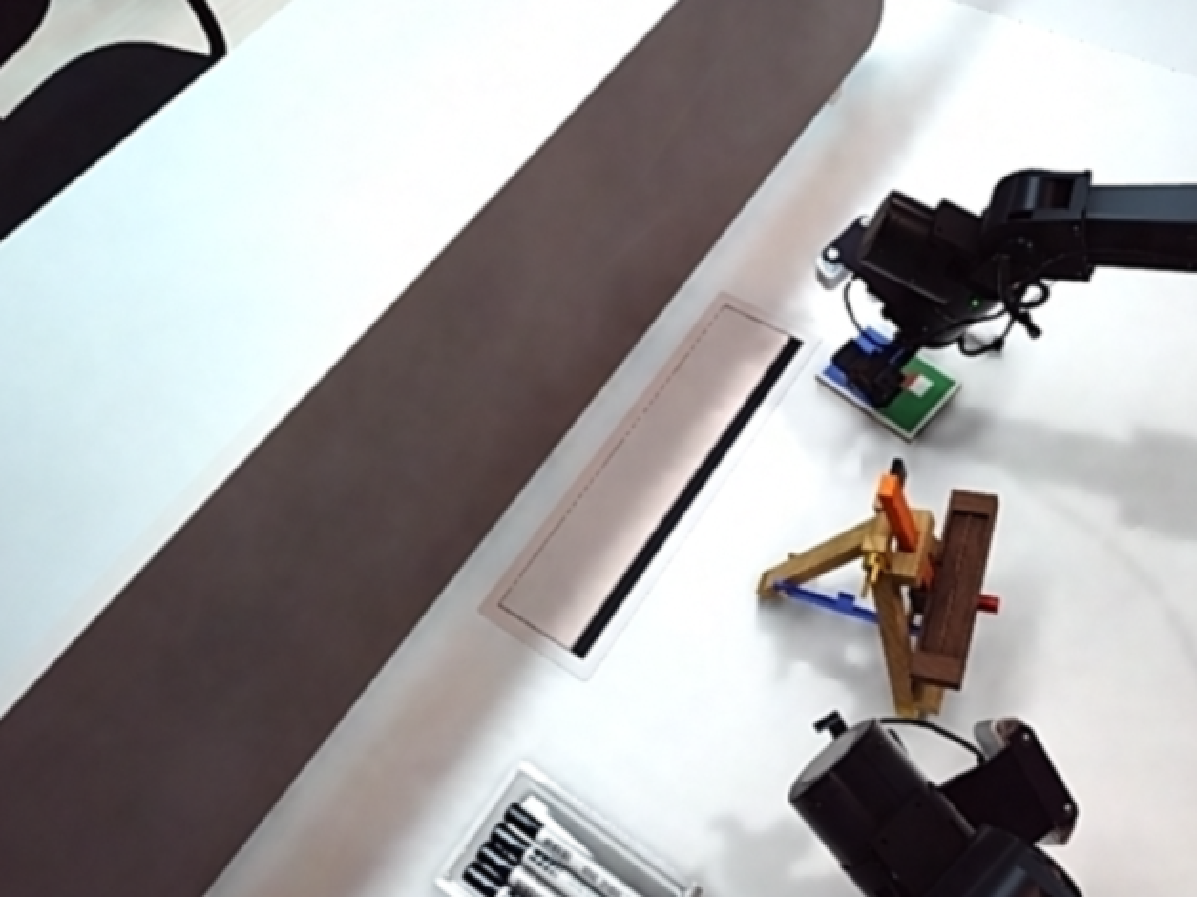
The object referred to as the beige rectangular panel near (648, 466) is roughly 36.6 centimeters long.
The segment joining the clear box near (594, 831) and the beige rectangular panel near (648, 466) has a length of 31.5 centimeters.
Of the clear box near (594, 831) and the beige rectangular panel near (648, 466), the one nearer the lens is the clear box.
